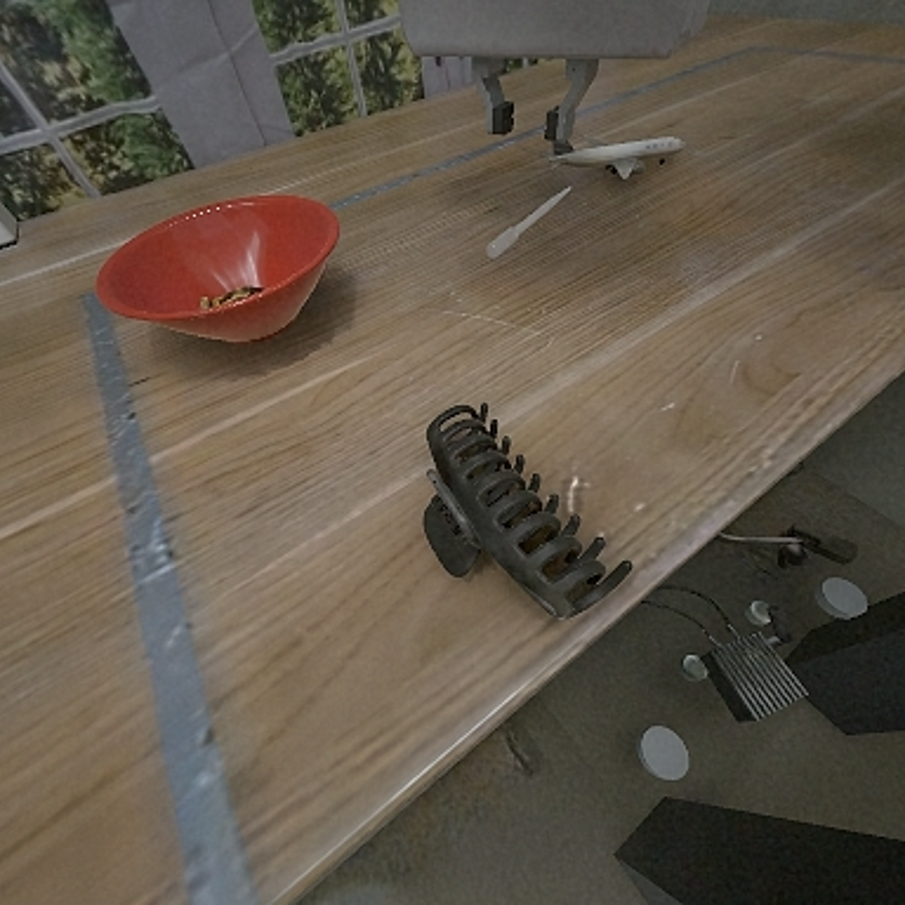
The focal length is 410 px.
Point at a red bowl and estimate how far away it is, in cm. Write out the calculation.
Position in the image: (140, 283)
Opposite edges: (99, 269), (322, 269)
Apparent size = 322 - 99 = 223 px
True size ≈ 15.5 cm
Depth = focal length * true size / apparent size = 410 * 15.5 / 223 = 28.5 cm
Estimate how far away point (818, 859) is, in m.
0.378
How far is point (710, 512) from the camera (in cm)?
19.3
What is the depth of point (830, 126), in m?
0.454
